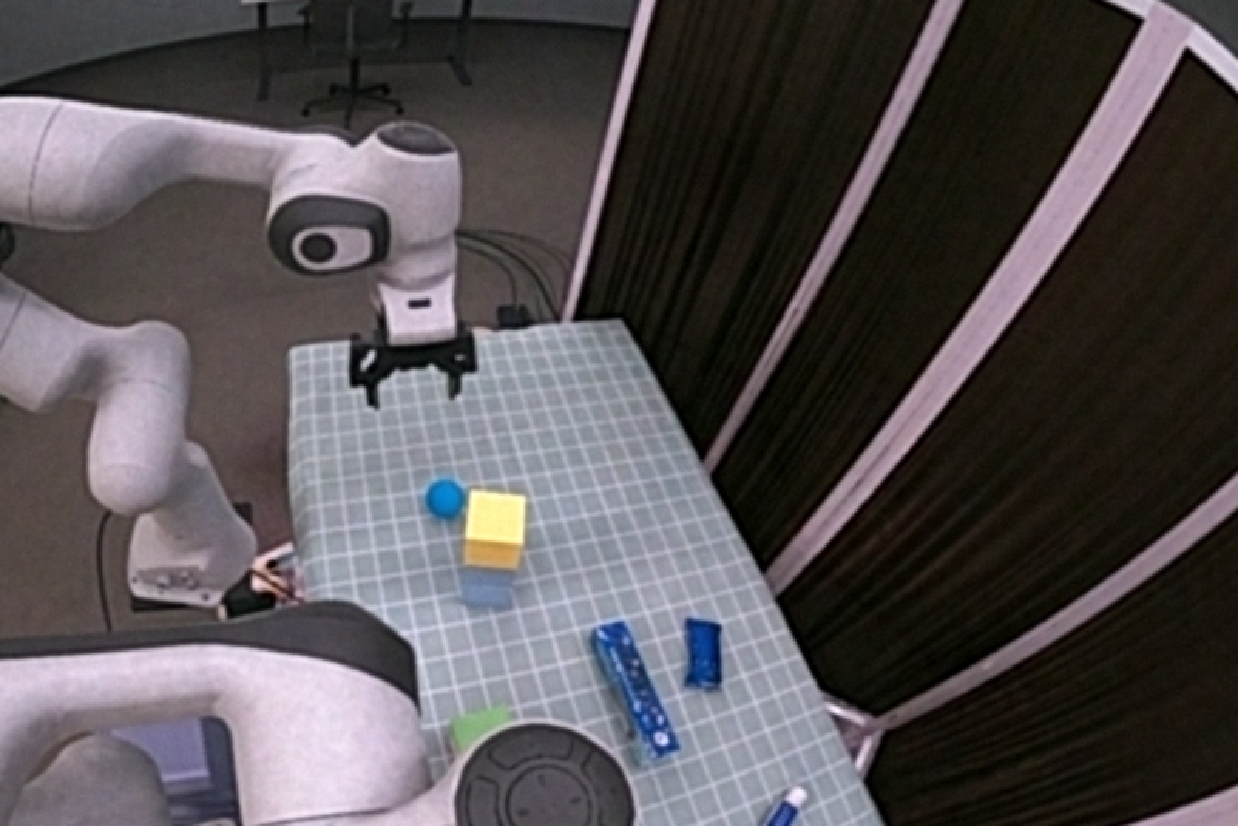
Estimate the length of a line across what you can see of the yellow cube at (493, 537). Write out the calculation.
Real size ≈ 9.5 cm
Edges: (491, 566), (498, 494)
Size in pixels = √((498 - 491)² + (566 - 494)²) = 72 px
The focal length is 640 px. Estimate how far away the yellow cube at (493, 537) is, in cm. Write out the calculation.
Depth = focal length · real size / size in pixels = 640 · 9.5 / 72 = 84.4 cm
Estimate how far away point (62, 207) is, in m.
0.357
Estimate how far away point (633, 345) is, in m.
1.355
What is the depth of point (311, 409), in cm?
108.1
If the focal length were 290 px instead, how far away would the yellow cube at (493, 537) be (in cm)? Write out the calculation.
Depth = focal length · real size / size in pixels = 290 · 9.5 / 72 = 38.3 cm
